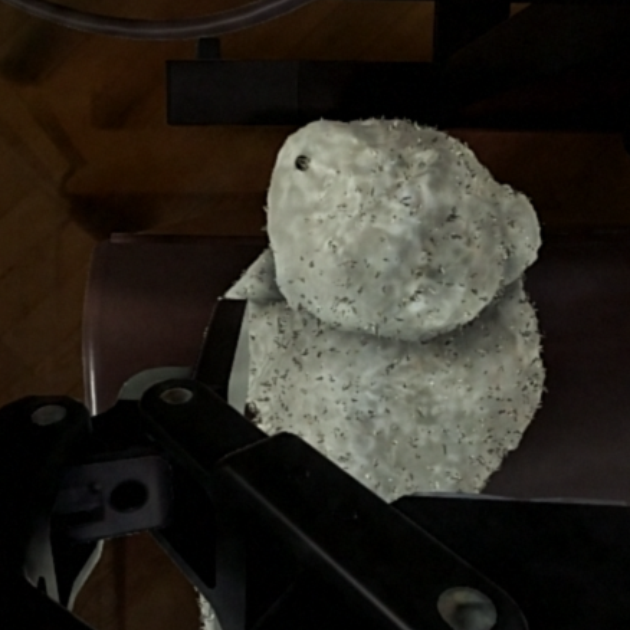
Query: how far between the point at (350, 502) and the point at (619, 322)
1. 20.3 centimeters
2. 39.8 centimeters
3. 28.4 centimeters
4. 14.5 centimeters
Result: 1
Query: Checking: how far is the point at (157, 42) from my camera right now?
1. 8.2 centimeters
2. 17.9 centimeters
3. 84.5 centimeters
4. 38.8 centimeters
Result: 3
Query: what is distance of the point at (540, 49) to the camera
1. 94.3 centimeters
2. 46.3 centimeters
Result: 2
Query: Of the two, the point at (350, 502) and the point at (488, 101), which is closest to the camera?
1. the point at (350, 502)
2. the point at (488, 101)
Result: 1
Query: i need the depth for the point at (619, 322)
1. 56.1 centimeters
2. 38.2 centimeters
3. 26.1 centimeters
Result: 3
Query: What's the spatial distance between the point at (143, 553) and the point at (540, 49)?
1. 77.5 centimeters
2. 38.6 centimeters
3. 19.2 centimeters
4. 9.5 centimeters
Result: 1
